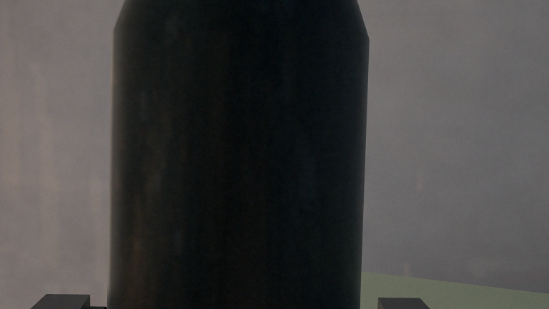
Depth to the point at 222,28, please.
Answer: 0.05 metres
Measure how far the point at 336,190 and the point at 132,308 are from each other.
Answer: 0.02 metres
What distance separates the point at 260,48 from the camera?
Answer: 0.05 metres
